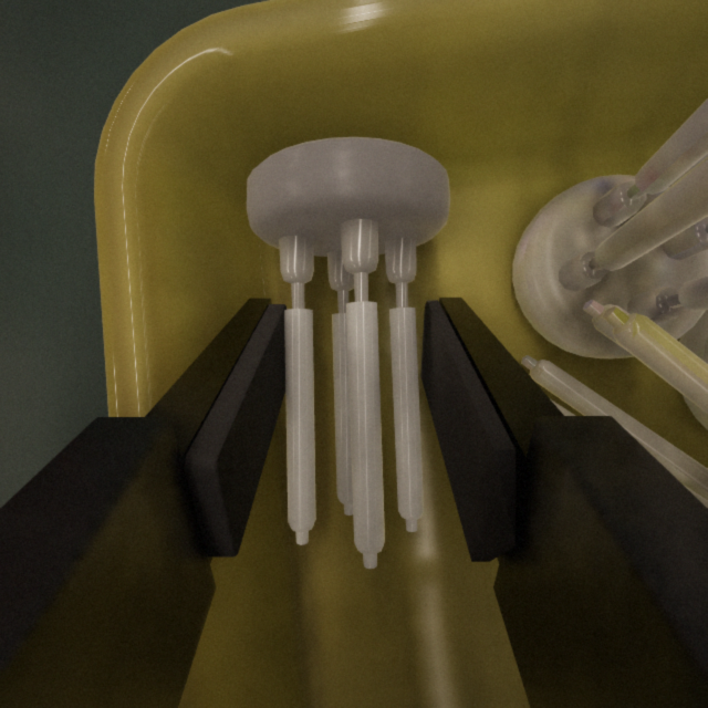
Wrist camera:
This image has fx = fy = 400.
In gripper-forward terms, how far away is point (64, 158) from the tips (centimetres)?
6.1 centimetres.
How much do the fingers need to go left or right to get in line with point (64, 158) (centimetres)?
Left: 8.7 centimetres.
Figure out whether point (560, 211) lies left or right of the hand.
Right.
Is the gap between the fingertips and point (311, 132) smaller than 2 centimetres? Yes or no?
No.
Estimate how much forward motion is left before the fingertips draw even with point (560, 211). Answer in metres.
0.012 metres.
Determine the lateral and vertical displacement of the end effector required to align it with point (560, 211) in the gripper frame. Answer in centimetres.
Right: 4.0 centimetres / up: 2.2 centimetres.
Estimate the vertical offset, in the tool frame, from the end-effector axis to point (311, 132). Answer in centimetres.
Up: 3.5 centimetres.
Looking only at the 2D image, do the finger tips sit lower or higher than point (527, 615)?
Higher.
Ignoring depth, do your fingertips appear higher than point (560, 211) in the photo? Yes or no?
No.
